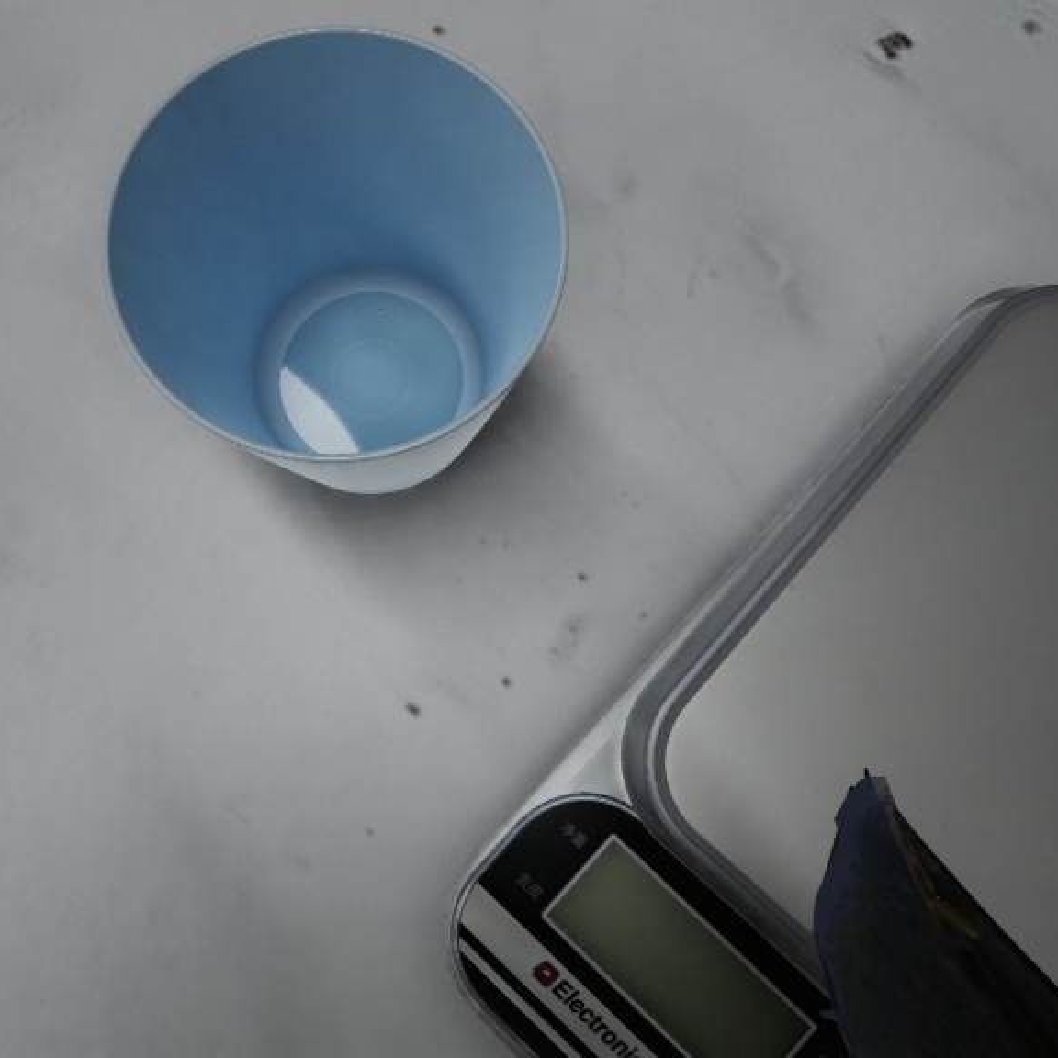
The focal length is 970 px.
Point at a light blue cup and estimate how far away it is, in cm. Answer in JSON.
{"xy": [315, 300], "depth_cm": 23.5}
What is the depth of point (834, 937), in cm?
10.5
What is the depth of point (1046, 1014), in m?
0.081
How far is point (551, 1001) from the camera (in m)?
0.194
